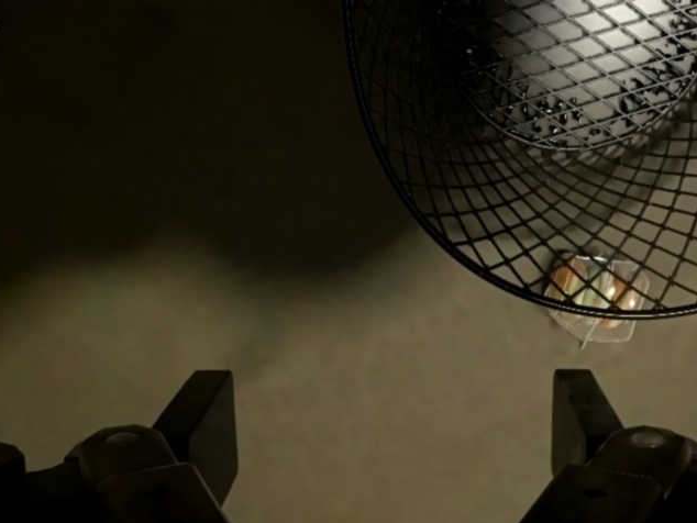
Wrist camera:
How far are the fingers' ends from the spot at pixel <484, 434>?
A. 482 mm B. 233 mm
=> B
Does the end effector need a leftward or rightward shift to align with the black wire mesh bowl at <651, 314>?
A. right B. left
=> A
How far forward along the gripper's axis does the black wire mesh bowl at <651, 314> sit relative to the gripper's fingertips?
A. 59 mm B. 95 mm C. 153 mm
=> B
